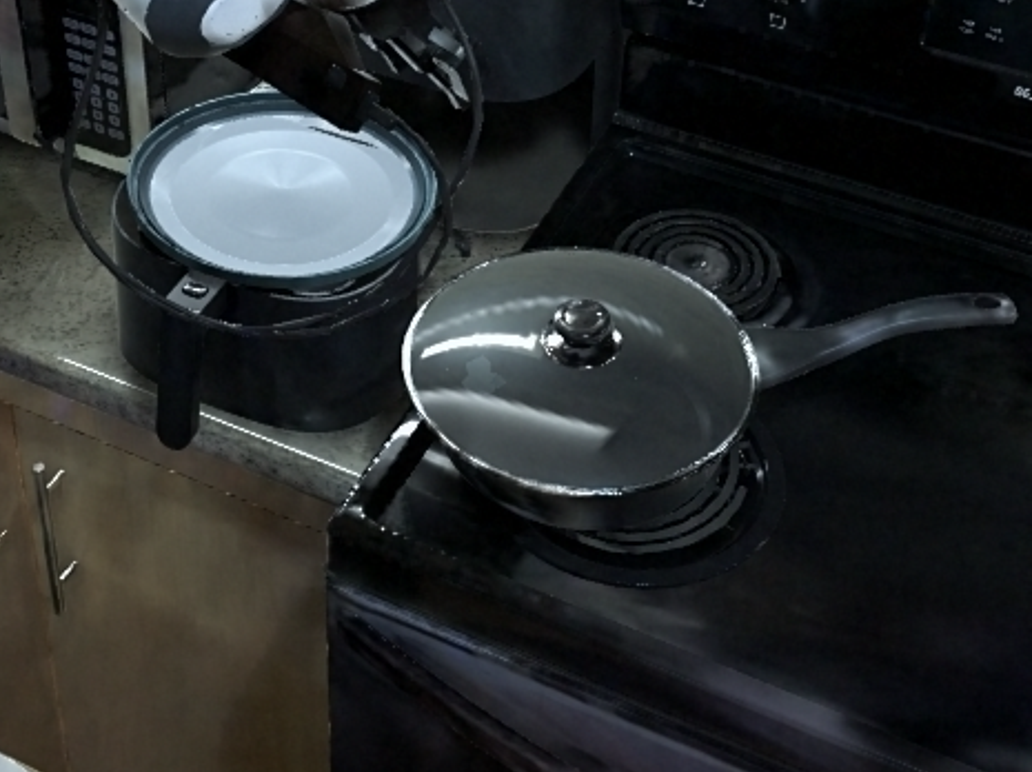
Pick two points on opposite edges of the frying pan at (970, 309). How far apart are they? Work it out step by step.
Actual span ≈ 19.4 cm
Opposite edges: (756, 357), (1002, 293)
Span in pixels = √((1002 − 756)² + (357 − 293)²) = 254 px
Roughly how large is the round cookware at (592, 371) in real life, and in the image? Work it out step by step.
Actual span ≈ 26.4 cm
Opposite edges: (404, 371), (759, 371)
Span in pixels = 759 − 404 = 355 px
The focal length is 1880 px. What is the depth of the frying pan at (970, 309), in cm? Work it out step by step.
Distance from the camera = focal length × actual span ÷ span in pixels = 1880 × 19.4 ÷ 254 = 143.6 cm
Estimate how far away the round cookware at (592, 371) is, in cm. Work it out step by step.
Distance from the camera = focal length × actual span ÷ span in pixels = 1880 × 26.4 ÷ 355 = 139.8 cm
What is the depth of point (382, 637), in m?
1.40
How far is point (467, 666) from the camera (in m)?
1.38
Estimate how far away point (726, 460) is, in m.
1.48
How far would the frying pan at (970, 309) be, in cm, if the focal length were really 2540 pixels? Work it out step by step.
Distance from the camera = focal length × actual span ÷ span in pixels = 2540 × 19.4 ÷ 254 = 194.0 cm
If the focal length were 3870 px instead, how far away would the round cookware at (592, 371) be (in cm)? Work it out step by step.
Distance from the camera = focal length × actual span ÷ span in pixels = 3870 × 26.4 ÷ 355 = 287.8 cm
